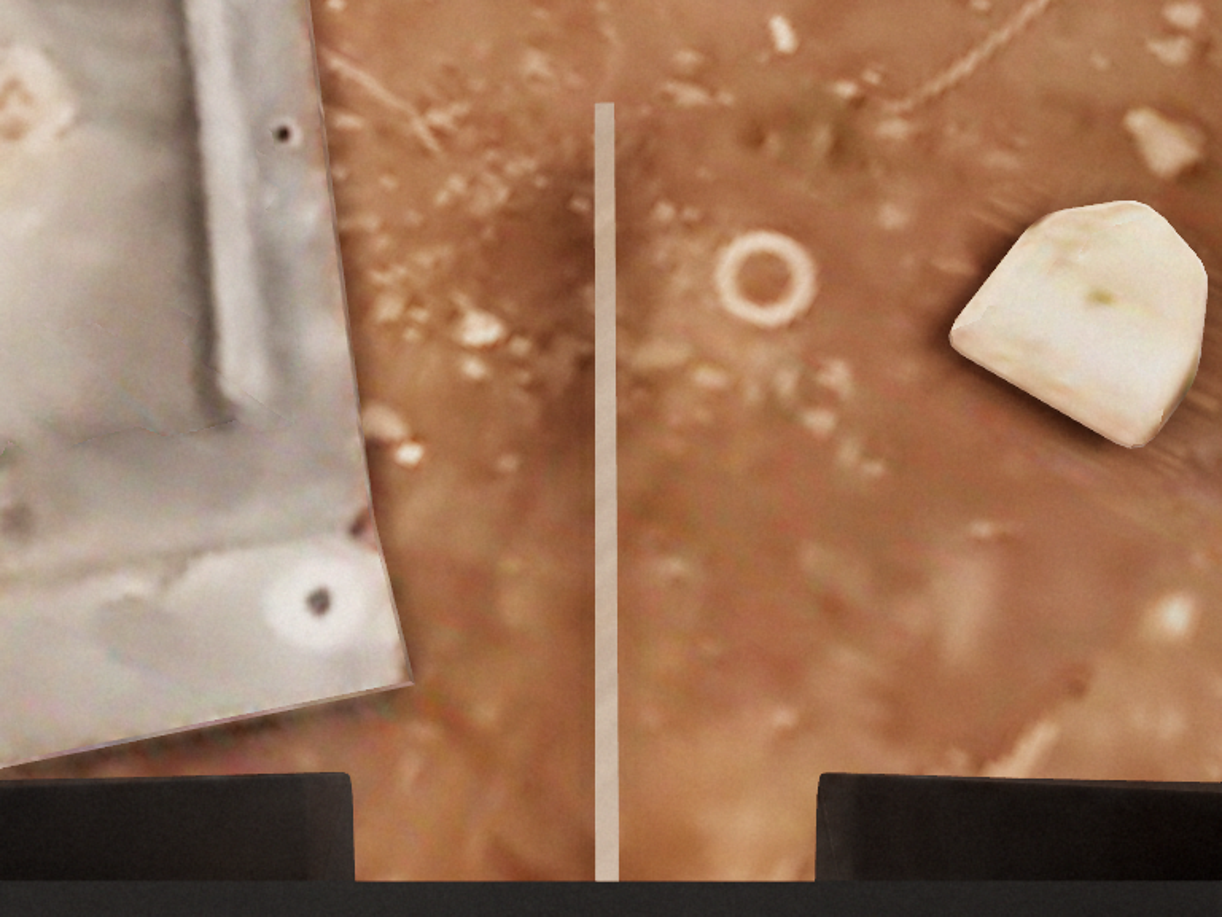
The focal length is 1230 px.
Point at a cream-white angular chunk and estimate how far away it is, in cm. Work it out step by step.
Location: (1084, 306)
Endpoints: (1045, 402), (1155, 211)
Span in the image = sqrt((1155 - 1045)^2 + (402 - 211)^2) = 220 px
Physical span ≈ 3.6 cm
Distance from the camera = focal length * physical span / span in the image = 1230 * 3.6 / 220 = 20.1 cm
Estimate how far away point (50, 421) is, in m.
0.187
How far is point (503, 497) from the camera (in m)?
0.192
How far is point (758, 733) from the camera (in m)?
0.182
